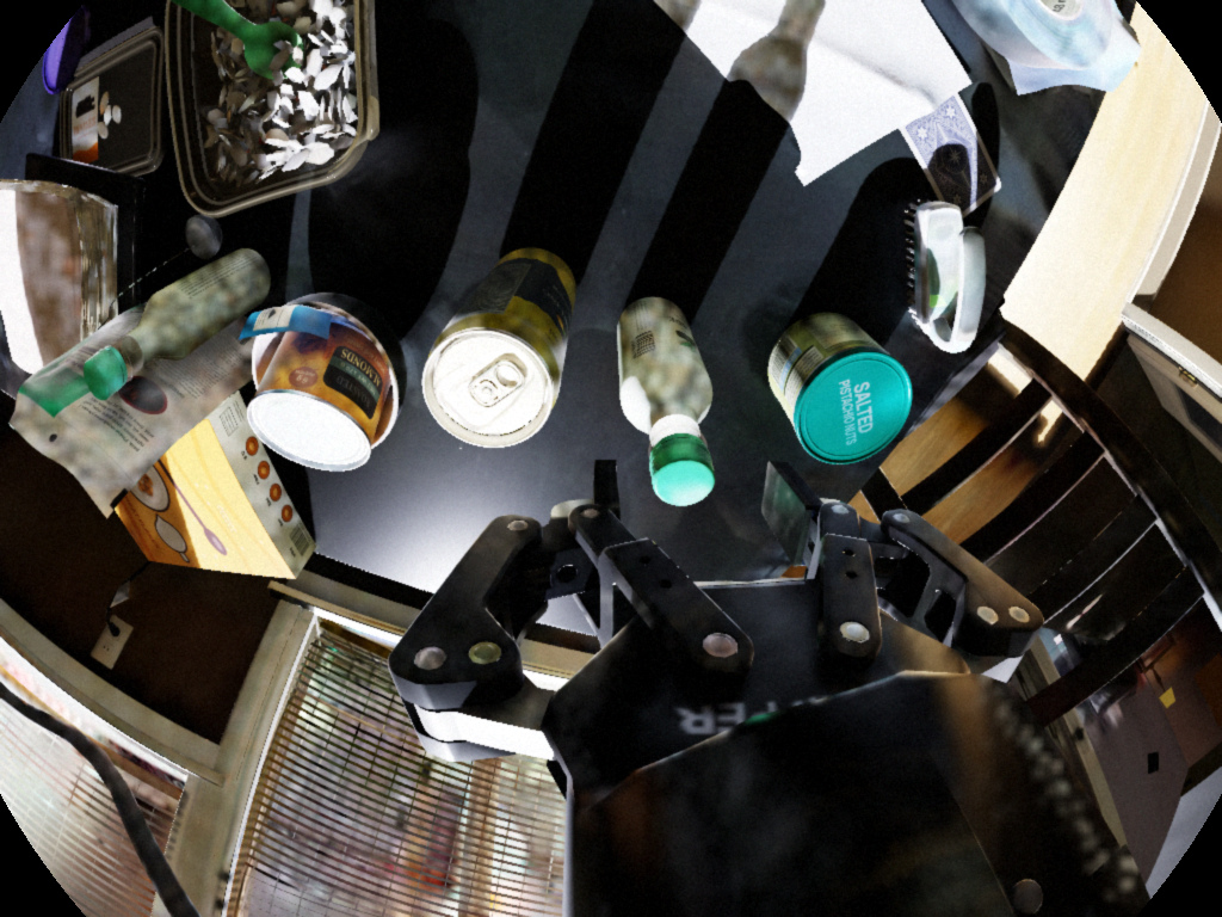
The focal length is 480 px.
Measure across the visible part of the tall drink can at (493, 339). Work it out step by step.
Real size ~ 5.1 cm
Opposite edges: (451, 318), (561, 373)
Size in the image = sqrt((561 - 451)**2 + (373 - 318)**2) = 123 px
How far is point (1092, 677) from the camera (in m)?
0.343
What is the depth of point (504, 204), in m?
0.265
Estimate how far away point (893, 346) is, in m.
0.323
